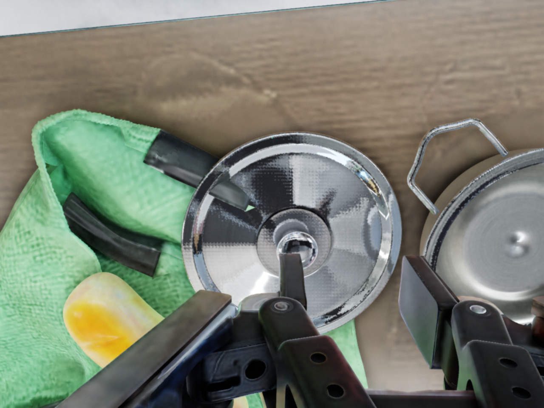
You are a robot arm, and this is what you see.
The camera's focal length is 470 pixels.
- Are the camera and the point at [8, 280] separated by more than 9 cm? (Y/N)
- Y
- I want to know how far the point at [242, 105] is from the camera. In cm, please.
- 20.2 cm
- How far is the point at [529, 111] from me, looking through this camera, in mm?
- 196 mm
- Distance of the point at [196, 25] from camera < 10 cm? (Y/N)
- N
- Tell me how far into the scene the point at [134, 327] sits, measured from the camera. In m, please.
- 0.196 m
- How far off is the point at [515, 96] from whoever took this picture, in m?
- 0.195 m
